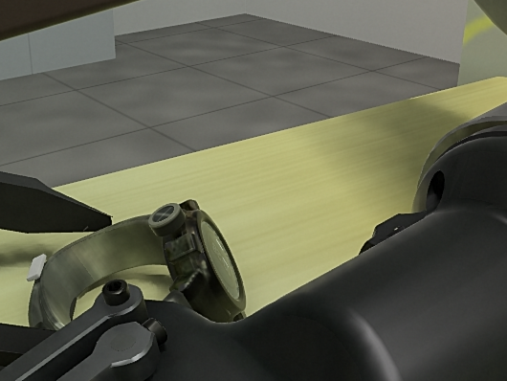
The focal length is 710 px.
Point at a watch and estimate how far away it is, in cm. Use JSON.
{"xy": [198, 283], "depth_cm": 23.5}
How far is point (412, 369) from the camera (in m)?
0.11
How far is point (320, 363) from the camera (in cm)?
11.7
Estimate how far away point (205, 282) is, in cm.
23.8
